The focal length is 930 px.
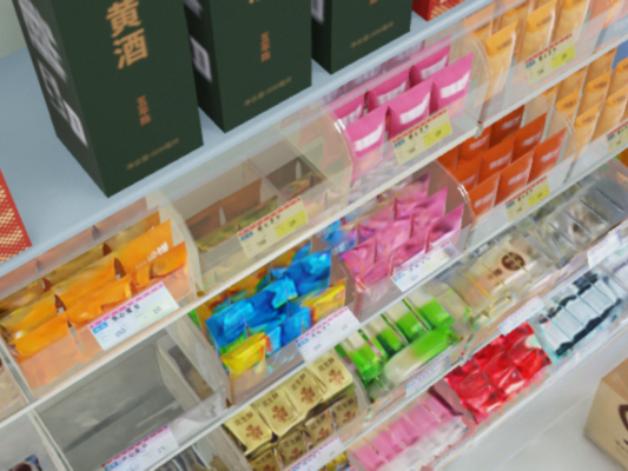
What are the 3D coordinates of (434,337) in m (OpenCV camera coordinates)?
(0.222, 0.189, 1.734)

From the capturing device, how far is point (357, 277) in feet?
4.736

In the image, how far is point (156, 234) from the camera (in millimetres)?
1115

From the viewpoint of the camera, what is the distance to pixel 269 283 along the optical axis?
4.661 ft

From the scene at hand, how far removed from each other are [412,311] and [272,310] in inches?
19.04

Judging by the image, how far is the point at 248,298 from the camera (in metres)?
1.399

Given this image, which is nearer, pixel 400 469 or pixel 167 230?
pixel 167 230

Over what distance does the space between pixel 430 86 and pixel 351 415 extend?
0.629 meters

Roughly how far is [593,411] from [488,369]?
0.523 metres

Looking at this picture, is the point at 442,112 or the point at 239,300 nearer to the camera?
the point at 442,112

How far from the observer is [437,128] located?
1.271 metres

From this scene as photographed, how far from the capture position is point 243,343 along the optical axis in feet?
4.492

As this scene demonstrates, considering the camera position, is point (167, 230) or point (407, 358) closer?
point (167, 230)

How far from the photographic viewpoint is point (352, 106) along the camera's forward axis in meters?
1.264

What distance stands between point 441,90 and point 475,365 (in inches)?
31.17

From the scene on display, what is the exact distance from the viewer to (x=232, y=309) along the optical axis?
136.5cm

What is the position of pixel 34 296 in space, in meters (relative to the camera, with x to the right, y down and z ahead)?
(-0.323, 0.070, 1.076)
